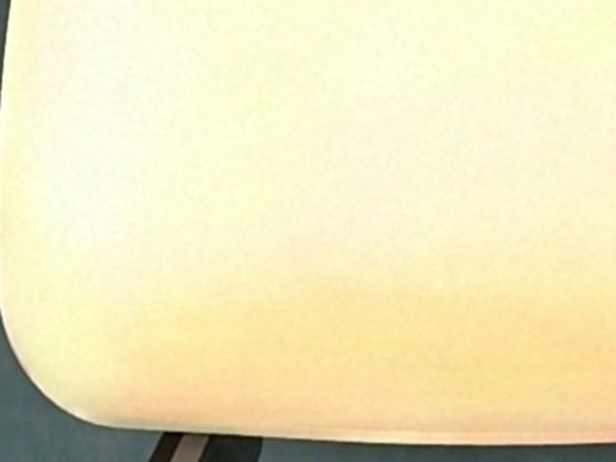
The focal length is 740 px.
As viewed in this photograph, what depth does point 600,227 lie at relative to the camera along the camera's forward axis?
10.6 cm

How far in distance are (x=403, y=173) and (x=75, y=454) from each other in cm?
19.9

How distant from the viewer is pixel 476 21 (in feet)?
0.363

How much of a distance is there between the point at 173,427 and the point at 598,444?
0.500ft

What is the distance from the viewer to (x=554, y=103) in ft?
0.353

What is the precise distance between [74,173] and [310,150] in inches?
1.65

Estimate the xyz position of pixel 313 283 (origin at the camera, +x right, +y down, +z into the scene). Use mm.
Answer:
(1, 8, 115)

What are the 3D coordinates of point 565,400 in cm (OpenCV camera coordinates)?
(4.0, 2.7, 11.0)

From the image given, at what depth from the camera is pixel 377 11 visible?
114mm

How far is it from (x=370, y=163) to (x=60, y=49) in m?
0.060

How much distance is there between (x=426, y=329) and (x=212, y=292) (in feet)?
0.113

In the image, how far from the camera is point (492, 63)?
11.0 centimetres

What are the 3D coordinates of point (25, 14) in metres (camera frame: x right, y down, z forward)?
(-0.055, -0.040, 0.132)

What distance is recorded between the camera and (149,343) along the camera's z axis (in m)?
0.121

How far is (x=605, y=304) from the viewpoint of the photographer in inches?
4.15

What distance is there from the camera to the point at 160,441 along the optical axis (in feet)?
0.455

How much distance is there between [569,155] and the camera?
0.351 ft
